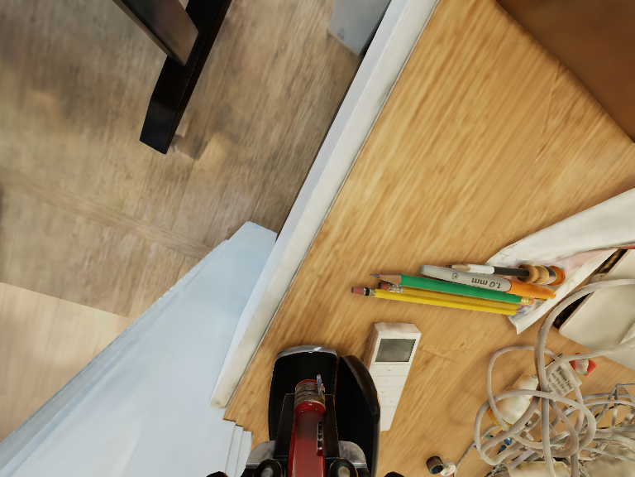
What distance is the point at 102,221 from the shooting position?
805mm

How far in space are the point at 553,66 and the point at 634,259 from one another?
0.697 feet

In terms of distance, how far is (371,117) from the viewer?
15.0cm

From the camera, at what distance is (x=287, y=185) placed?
0.858m

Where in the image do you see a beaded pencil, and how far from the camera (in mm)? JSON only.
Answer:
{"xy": [552, 275], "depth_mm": 182}

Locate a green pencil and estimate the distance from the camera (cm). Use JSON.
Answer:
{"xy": [467, 289], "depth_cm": 18.6}

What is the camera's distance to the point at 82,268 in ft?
2.773

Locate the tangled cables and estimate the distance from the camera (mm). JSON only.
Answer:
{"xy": [574, 444], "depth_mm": 196}

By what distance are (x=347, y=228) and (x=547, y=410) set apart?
26.0 centimetres

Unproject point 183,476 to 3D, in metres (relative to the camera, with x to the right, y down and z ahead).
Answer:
(-0.107, 0.189, 0.161)

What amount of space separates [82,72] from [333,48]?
849mm

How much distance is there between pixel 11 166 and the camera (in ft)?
2.345

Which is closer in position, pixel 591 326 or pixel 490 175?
pixel 490 175

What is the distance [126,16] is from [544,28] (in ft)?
3.517

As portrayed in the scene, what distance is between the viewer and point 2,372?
0.927 m

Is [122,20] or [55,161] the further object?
[55,161]

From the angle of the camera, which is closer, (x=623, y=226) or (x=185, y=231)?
(x=623, y=226)

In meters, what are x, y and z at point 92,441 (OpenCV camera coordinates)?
(-0.172, 0.155, 0.155)

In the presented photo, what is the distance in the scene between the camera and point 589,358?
26.1 centimetres

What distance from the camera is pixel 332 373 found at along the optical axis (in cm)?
19.8

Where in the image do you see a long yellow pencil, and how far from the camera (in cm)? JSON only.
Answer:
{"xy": [359, 290], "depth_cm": 17.6}
